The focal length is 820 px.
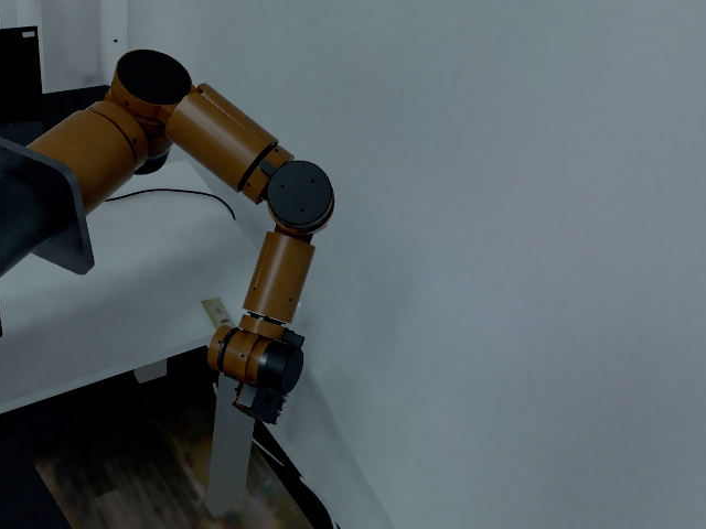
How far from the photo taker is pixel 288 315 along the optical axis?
4.324 feet

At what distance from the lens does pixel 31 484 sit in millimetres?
1726

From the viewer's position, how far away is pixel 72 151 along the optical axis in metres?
1.18

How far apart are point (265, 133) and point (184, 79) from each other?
170mm

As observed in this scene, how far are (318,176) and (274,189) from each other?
6.8cm

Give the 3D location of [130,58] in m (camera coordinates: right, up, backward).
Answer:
(-0.352, 0.326, -1.290)

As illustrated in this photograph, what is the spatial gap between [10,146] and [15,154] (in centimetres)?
1.7

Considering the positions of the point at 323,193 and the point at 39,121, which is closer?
the point at 323,193

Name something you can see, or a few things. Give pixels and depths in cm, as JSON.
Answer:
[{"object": "yellow-green packet", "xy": [220, 311], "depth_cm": 171.0}]

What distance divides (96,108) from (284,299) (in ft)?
1.36

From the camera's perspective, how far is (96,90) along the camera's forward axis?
1844mm

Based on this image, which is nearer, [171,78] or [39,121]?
[171,78]

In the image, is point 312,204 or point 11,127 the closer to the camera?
point 312,204

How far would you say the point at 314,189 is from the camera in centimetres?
121.6

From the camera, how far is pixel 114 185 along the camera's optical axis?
1.24 m

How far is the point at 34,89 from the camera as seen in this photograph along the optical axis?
163.4 cm

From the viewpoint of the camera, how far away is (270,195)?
1213 millimetres

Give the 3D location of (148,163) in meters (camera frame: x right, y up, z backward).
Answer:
(-0.346, 0.170, -1.375)
